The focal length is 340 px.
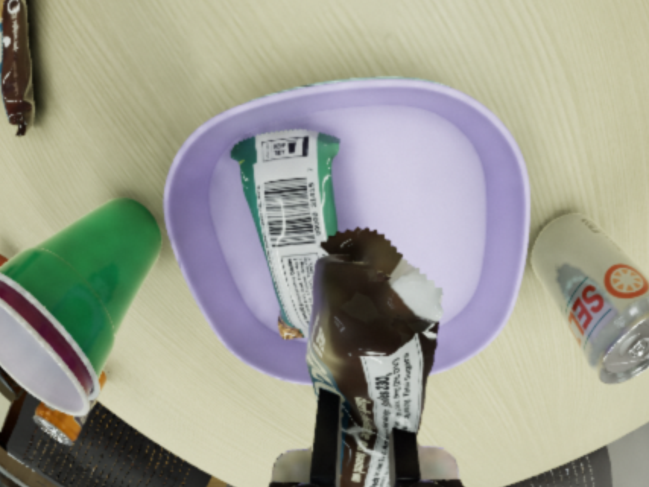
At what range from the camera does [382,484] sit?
11.3 cm

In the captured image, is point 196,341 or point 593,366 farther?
point 196,341

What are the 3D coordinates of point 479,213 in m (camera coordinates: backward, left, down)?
(-0.175, -0.085, -0.017)

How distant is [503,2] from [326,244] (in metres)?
0.166

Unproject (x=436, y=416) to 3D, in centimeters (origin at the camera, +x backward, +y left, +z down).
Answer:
(-32.0, -11.7, 18.5)

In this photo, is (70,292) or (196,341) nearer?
(70,292)

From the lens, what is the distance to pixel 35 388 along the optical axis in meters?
0.145

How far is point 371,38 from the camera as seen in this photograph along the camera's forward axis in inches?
6.13

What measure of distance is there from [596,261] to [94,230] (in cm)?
28.2

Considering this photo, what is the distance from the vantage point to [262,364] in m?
0.220

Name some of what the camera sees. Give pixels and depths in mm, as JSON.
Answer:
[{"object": "seltzer can", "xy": [605, 334], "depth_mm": 118}, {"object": "green cup", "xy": [98, 288], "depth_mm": 153}, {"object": "snack bar", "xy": [380, 350], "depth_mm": 62}]

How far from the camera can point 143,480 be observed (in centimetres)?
53.1

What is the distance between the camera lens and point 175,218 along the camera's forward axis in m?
0.166

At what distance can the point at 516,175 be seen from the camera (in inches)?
5.42

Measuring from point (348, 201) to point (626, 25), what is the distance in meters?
0.211

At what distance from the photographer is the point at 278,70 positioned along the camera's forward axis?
16.9 cm

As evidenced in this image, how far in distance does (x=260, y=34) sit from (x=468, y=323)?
213 millimetres

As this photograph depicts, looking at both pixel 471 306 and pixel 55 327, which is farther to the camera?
pixel 471 306
